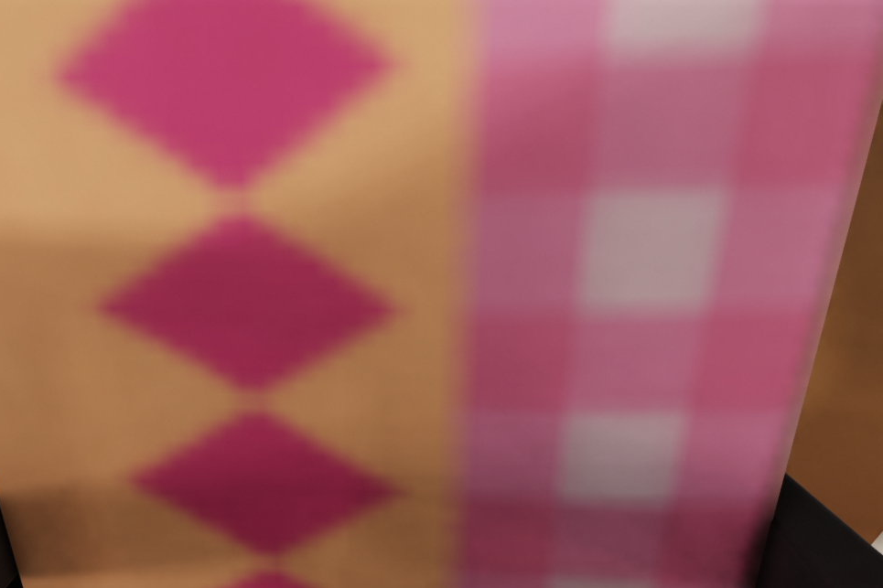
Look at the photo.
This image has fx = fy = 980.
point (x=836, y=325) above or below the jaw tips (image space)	above
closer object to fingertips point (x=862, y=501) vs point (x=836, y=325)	point (x=836, y=325)
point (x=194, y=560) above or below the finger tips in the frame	below
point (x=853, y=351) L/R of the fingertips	right
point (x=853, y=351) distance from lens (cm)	44.5
